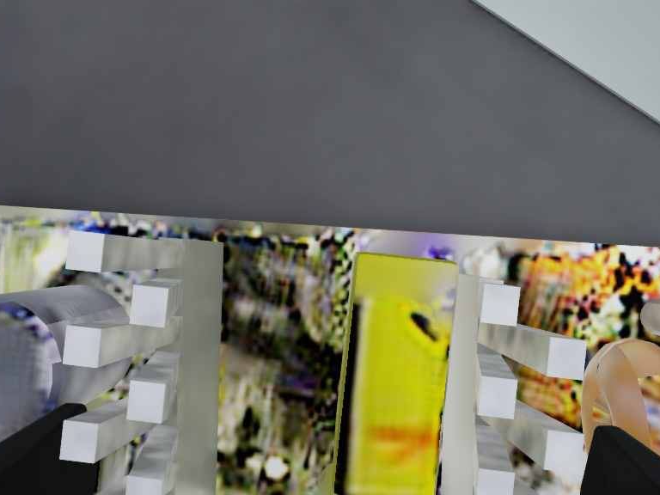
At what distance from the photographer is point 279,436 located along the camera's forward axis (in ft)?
0.457

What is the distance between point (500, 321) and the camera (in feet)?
0.267

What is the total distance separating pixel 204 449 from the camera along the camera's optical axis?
127mm

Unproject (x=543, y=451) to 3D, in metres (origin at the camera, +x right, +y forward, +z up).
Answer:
(0.023, 0.082, -0.022)

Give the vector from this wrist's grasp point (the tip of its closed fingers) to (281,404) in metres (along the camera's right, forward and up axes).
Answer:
(-0.010, 0.031, 0.000)

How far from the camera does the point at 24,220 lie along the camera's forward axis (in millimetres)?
141

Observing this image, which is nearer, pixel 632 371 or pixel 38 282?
pixel 632 371

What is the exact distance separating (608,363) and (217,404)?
0.068m

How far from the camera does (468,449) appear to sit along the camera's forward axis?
0.110 metres

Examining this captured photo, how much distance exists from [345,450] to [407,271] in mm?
24

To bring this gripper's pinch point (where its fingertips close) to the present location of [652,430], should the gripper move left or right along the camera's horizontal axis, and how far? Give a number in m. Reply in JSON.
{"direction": "right", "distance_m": 0.045}

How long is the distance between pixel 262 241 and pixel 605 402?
6.5 cm

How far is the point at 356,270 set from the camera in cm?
9.8

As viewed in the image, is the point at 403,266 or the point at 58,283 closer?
the point at 403,266

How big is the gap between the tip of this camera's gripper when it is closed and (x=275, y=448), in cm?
3.4

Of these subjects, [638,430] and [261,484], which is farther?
[261,484]

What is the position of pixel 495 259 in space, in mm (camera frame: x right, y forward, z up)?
(30, 139, -2)

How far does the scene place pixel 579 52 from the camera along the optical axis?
0.455 feet

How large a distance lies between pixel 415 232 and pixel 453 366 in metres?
0.026

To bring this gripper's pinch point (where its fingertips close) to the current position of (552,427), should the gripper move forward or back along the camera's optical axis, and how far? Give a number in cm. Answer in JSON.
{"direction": "back", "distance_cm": 2.5}

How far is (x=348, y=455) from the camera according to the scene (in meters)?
0.097

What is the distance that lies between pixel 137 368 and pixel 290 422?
3.0cm

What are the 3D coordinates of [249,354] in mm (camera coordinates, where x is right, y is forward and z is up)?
(-15, 140, -20)

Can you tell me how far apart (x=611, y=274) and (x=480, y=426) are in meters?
0.049

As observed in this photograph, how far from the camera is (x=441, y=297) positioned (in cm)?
9.7
